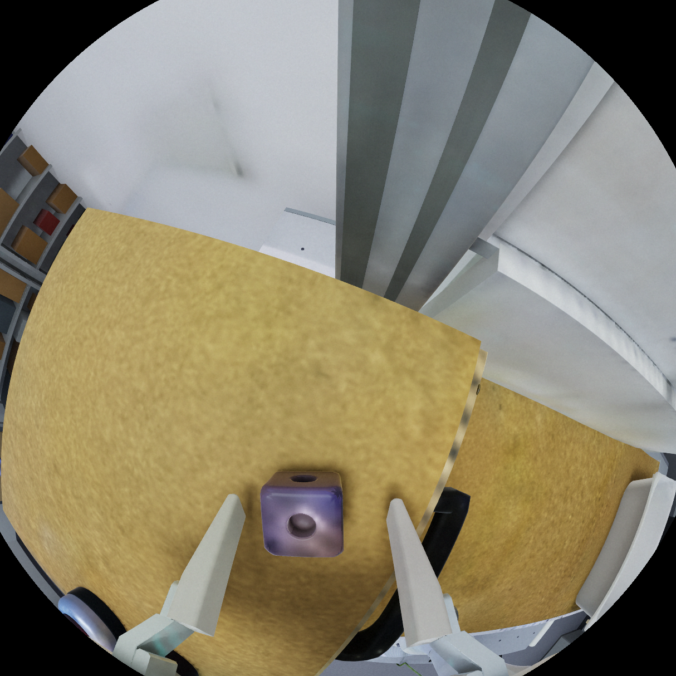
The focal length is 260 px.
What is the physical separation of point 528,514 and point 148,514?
0.53m

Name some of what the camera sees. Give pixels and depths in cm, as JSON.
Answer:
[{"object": "purple block", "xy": [309, 520], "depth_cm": 9.5}]

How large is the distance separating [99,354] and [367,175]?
8.12 inches

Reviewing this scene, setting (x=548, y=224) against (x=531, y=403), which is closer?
(x=548, y=224)

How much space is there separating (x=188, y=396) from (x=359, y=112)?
6.40 inches

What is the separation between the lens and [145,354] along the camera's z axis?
0.449 ft

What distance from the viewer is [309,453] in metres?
0.13

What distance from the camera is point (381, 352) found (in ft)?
0.46

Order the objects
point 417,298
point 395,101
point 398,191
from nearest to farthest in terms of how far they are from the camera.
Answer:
point 395,101 → point 398,191 → point 417,298

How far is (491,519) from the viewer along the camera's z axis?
0.30 meters

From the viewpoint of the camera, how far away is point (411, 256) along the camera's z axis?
0.501 ft

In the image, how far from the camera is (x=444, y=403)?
0.14 meters

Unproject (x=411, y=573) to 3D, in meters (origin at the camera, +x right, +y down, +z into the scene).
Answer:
(0.026, 0.083, 0.065)

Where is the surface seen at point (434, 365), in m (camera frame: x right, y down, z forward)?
(0.054, 0.015, 0.141)

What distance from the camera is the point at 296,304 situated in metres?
0.15

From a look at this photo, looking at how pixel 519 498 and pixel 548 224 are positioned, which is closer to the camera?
pixel 548 224

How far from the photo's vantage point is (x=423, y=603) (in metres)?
0.05

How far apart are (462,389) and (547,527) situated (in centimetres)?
47.9
